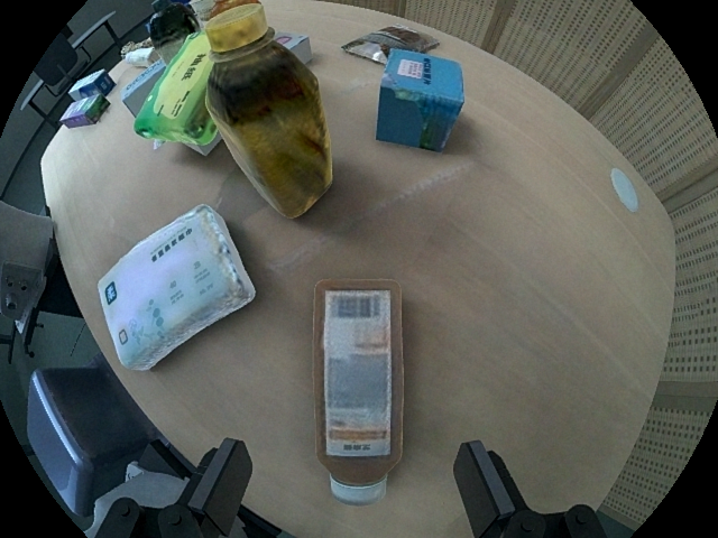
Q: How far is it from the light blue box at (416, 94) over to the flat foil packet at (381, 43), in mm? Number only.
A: 200
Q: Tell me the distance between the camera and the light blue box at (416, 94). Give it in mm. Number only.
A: 180
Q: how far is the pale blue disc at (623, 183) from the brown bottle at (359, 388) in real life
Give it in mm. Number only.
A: 480
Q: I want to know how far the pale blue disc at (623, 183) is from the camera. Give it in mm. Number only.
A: 250
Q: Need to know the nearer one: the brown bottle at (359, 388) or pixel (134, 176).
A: brown bottle at (359, 388)
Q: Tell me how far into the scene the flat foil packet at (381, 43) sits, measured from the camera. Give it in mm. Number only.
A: 274
